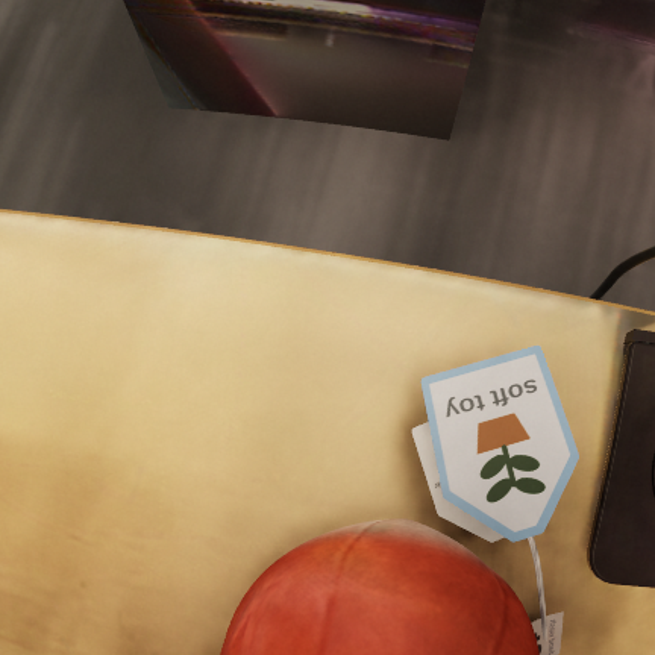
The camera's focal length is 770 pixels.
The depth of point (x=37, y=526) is twenty-two centimetres.
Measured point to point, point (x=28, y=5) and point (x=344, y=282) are one hundred twenty-nine centimetres apart.
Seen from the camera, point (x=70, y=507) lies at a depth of twenty-two centimetres.
